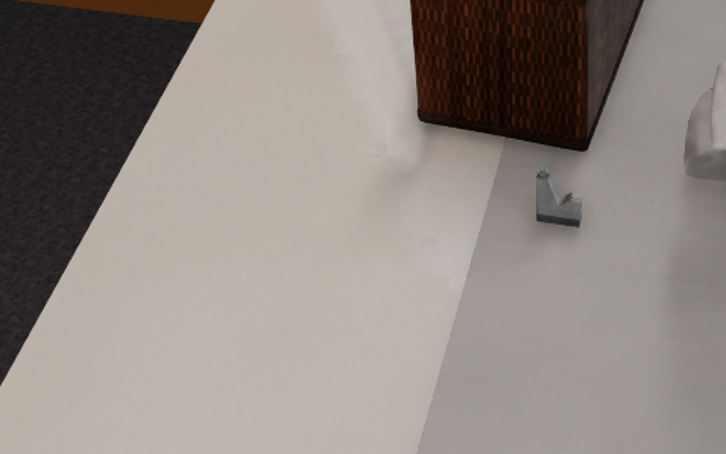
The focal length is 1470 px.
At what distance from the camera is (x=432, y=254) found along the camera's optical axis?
1.07 metres

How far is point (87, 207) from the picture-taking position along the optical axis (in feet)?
6.99

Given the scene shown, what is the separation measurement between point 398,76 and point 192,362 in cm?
31.1

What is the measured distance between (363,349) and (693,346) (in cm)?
22.4

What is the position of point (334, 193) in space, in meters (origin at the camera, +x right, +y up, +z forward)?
(-0.021, 0.025, 1.113)

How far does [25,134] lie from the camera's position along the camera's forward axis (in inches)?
88.21

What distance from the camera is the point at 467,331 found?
3.324 feet

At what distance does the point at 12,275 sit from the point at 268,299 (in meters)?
1.09

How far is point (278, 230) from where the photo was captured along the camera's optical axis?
3.588 ft

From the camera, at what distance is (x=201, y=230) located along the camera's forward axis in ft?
3.61

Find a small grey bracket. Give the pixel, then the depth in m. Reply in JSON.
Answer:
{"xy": [564, 208], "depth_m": 1.055}

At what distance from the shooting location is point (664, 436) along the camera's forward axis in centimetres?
94.4

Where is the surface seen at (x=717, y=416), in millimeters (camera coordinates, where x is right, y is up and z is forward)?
(230, -123, 950)

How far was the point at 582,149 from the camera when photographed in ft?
3.65
